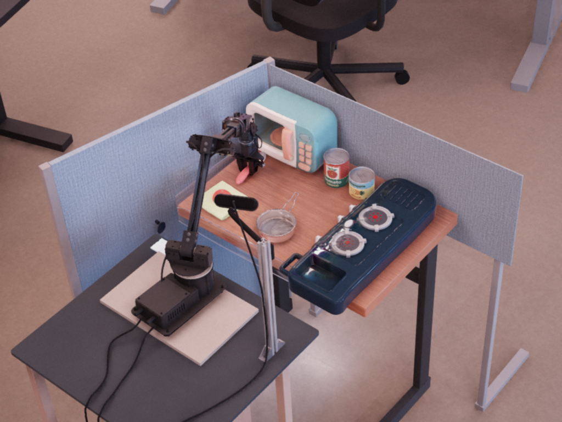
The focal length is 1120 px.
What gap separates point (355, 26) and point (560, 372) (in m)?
1.390

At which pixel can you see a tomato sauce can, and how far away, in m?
(338, 177), 2.864 m

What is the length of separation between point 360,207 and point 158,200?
573mm

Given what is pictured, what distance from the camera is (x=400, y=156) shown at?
282.8 centimetres

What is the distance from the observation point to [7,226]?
3.900 m

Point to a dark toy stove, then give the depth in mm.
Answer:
(370, 231), 2707 mm

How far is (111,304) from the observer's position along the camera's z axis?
8.594ft

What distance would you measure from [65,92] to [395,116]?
1323 millimetres

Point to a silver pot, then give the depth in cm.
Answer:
[280,220], 280.5 cm

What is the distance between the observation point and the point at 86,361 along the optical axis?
98.69 inches

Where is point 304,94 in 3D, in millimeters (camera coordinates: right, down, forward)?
(61, -307, 2936)

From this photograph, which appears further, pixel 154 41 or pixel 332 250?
pixel 154 41

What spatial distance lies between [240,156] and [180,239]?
1.182 ft

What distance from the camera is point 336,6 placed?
3.956 meters

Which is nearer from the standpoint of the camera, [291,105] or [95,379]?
[95,379]

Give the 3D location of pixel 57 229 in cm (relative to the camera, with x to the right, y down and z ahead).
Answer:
(-56.6, 4.8, 282.6)

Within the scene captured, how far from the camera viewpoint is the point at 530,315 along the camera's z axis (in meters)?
3.488

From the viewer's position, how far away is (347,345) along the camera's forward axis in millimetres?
3433

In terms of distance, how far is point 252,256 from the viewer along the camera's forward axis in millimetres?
2292

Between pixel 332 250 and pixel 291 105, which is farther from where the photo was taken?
pixel 291 105
